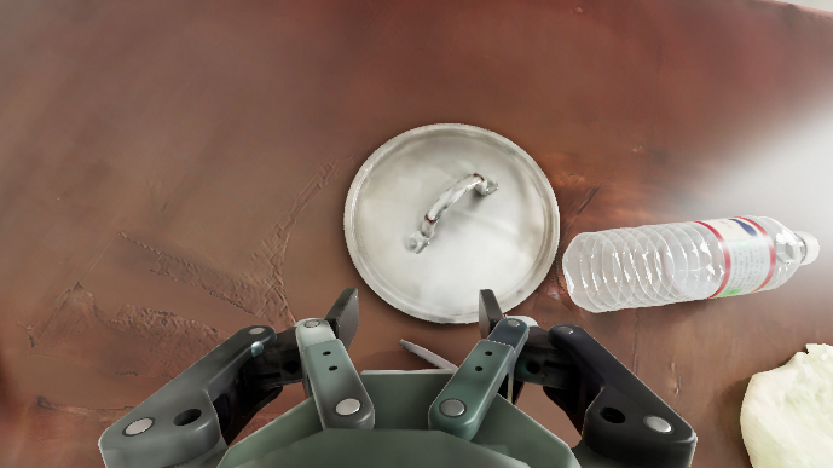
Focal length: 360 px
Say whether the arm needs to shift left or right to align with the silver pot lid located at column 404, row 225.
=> left
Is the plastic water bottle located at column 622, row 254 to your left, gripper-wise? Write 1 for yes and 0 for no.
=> 0
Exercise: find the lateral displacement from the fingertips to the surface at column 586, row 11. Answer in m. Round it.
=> 0.18 to the right
